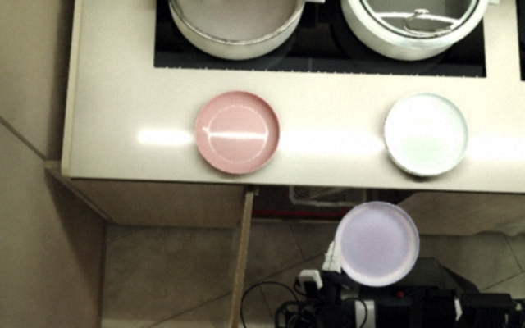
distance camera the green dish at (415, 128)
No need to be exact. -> 1.6 metres
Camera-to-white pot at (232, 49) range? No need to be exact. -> 1.6 metres
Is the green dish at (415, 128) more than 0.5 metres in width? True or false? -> False
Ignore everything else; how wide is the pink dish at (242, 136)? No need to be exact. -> 0.2 metres
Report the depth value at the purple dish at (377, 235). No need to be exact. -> 1.6 metres
